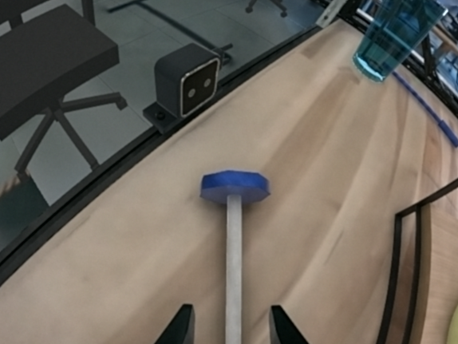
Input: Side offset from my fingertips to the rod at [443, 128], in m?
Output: 0.362 m to the right.
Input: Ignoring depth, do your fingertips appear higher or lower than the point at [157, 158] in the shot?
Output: Lower.
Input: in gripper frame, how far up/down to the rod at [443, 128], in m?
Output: 0.022 m up.
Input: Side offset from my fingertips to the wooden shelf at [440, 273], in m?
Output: 0.169 m to the right.
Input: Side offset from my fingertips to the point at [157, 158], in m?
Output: 0.056 m to the left.
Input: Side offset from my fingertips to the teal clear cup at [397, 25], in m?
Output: 0.215 m to the right.
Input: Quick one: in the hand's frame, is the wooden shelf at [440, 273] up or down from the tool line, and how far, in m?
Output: 0.048 m down.
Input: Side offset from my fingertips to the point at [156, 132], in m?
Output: 0.061 m to the left.
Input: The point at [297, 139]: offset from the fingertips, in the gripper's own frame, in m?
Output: 0.060 m to the right / 0.030 m up / 0.153 m forward.
